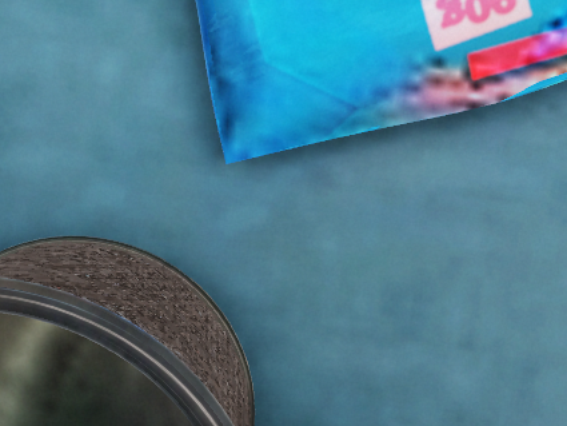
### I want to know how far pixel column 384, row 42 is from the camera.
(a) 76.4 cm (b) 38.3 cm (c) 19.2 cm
(c) 19.2 cm

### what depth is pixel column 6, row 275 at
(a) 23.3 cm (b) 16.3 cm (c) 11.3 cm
(b) 16.3 cm

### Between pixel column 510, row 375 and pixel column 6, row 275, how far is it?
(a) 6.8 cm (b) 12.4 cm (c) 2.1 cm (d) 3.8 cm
(b) 12.4 cm

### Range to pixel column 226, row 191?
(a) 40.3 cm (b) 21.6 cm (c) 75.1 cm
(b) 21.6 cm

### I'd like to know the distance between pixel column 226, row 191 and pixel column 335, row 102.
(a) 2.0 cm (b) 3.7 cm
(b) 3.7 cm

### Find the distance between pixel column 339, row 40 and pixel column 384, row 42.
0.9 cm

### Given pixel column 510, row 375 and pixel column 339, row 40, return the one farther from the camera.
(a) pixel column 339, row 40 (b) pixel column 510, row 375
(b) pixel column 510, row 375

